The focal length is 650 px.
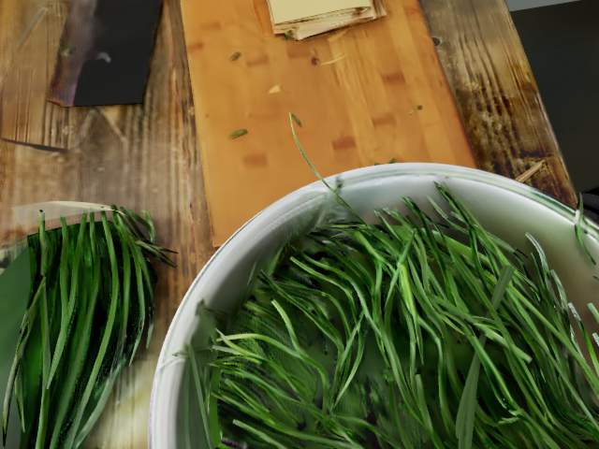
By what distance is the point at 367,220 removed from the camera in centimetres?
55.4

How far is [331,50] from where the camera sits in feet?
2.277

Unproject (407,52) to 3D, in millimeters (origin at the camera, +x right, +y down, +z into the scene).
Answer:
(113, -180, 686)

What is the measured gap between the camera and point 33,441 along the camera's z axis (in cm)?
50.9

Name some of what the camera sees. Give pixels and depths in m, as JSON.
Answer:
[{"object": "cleaver", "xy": [84, 65], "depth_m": 0.728}, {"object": "green chive leaf", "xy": [494, 338], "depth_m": 0.486}]

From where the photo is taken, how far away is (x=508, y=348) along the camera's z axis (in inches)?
18.95

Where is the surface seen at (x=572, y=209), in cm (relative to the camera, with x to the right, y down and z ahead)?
(20.6, -1.2, 49.3)

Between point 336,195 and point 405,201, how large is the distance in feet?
0.198

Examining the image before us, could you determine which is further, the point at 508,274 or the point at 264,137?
the point at 264,137

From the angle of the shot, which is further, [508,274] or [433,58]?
[433,58]

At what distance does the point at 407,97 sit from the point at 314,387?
1.028ft

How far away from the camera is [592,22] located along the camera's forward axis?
1.606 m

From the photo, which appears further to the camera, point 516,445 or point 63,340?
point 63,340

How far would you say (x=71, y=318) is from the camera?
0.544 m

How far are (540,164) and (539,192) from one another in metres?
0.147

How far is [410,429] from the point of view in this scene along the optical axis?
48.7 centimetres

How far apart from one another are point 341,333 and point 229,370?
9.2 centimetres

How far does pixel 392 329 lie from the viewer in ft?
1.681
